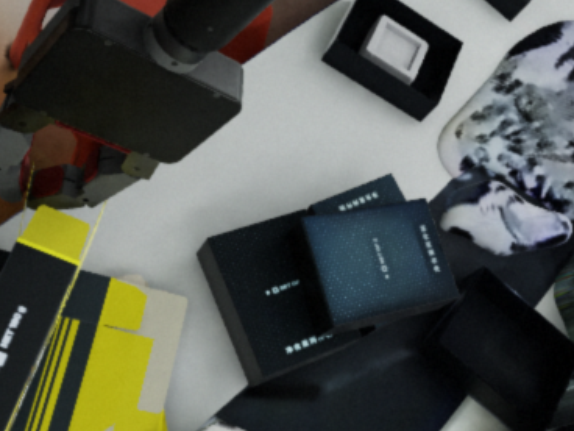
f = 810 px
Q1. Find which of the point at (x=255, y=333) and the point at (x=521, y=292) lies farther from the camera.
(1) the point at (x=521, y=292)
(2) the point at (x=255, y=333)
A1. 1

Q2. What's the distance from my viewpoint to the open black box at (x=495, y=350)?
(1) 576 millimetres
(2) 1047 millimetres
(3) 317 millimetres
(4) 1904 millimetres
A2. 2

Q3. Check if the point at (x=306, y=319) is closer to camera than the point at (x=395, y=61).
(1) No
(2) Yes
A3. 2

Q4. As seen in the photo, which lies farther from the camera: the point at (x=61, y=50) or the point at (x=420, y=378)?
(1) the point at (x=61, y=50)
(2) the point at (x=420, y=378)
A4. 2

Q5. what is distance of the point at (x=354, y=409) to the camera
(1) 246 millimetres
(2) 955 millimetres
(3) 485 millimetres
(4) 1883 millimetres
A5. 2

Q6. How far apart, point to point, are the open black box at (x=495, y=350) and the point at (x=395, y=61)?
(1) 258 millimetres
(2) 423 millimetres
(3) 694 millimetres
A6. 2

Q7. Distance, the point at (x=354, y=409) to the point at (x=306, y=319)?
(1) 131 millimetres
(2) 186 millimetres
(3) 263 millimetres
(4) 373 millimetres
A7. 1

